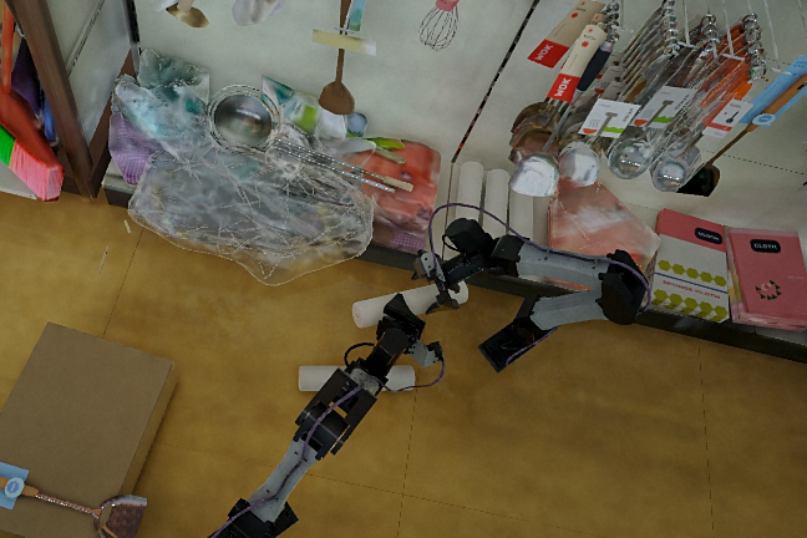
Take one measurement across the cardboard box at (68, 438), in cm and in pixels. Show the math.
Real size ≈ 34.0 cm
Opposite edges: (46, 494), (109, 340)
Size in the image = √((109 − 46)² + (494 − 340)²) = 166 px
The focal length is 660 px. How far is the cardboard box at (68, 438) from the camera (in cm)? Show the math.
Depth = focal length × real size / size in the image = 660 × 34.0 / 166 = 135.2 cm
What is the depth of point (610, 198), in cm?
187.1
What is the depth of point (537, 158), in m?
1.372
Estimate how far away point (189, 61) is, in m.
1.728
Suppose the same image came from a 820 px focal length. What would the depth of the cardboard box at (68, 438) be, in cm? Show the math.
Depth = focal length × real size / size in the image = 820 × 34.0 / 166 = 168.0 cm
